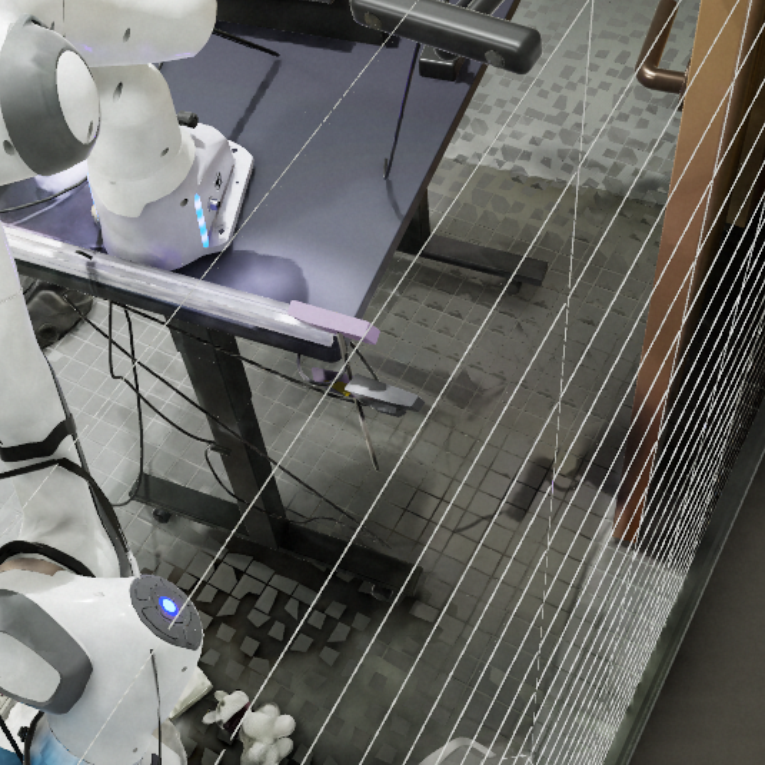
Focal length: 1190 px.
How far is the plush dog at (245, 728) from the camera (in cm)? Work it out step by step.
Actual size ≈ 15.9 cm
Edges: (206, 714), (292, 746)
Size in pixels = √((292 − 206)² + (746 − 714)²) = 92 px
Depth = focal length × actual size / size in pixels = 1190 × 15.9 / 92 = 205.7 cm
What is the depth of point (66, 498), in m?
0.982
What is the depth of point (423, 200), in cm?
242.9
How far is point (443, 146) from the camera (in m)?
1.506
